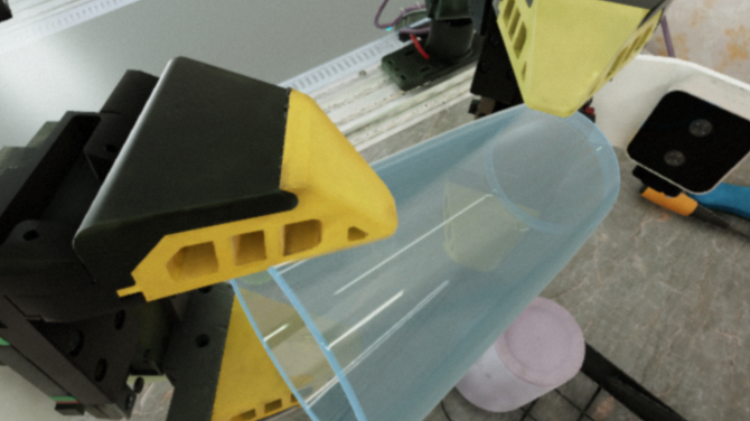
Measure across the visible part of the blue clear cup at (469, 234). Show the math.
Actual size ≈ 15.3 cm
Edges: (288, 386), (597, 127)
Apparent size = √((597 - 288)² + (386 - 127)²) = 403 px
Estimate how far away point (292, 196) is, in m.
0.080
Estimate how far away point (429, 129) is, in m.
0.553
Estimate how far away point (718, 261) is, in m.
0.450
